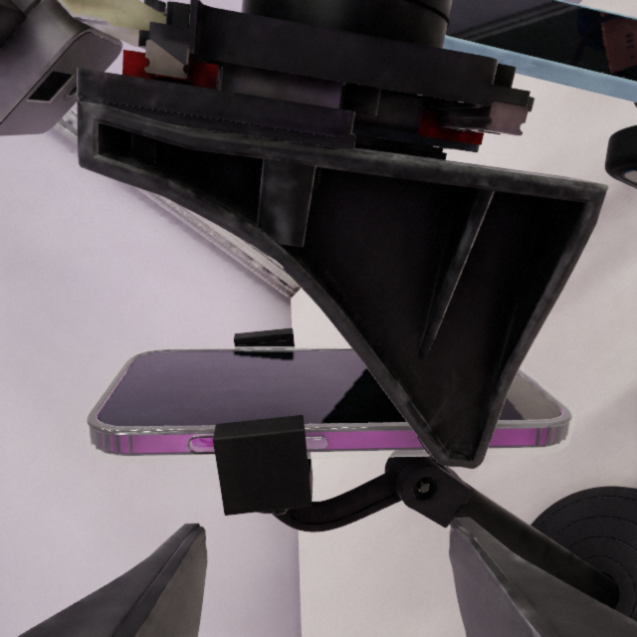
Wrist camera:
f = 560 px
Depth-wise, along the approach, the point at (x=412, y=597) lies in front of the fingers by 9 inches.
The distance from the fingertips to the point at (x=605, y=230) is 14 inches.
To aim the arm at the point at (x=616, y=390), jog it 7 inches to the right and 1 inch up.
For a straight-on approach to the point at (x=412, y=597), shift the end effector 2 inches to the right and 4 inches down.
